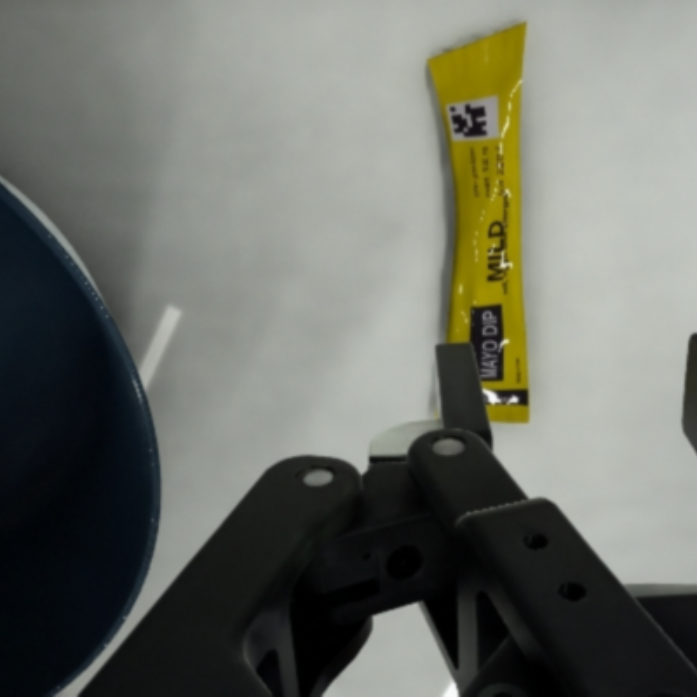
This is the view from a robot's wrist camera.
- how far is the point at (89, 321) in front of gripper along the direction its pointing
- 7.5 cm
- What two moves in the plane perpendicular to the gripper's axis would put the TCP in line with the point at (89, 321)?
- left by 11.9 cm, down by 1.4 cm
